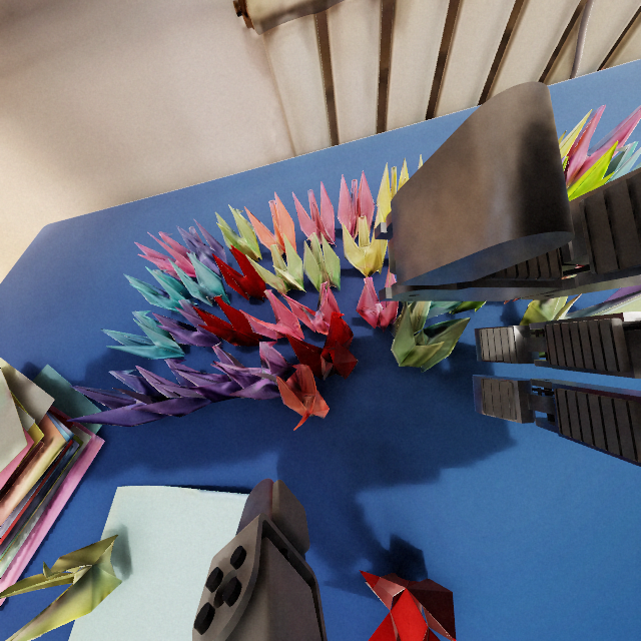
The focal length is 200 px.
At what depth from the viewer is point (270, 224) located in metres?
0.30

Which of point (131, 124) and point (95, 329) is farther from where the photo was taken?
point (131, 124)

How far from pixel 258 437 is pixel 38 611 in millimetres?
203

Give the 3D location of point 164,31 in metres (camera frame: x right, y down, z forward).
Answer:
(-0.221, -0.410, 0.289)

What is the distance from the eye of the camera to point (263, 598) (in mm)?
47

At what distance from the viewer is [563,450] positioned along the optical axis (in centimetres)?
13.8

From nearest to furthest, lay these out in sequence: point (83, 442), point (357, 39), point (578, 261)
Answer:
point (578, 261), point (83, 442), point (357, 39)

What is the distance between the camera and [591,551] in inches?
4.63

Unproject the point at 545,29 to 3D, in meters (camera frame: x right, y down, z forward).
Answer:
(0.298, -0.386, 0.270)

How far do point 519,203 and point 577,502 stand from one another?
209 mm

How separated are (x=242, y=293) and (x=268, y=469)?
6.73 inches

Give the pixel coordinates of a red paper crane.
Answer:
[425,594]

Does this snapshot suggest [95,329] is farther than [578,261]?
Yes

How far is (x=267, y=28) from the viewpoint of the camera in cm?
25.7

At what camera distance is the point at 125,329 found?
0.26m

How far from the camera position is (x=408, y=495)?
14.3 cm

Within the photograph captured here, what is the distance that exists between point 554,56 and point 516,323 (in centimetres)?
50.0

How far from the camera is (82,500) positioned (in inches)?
7.25
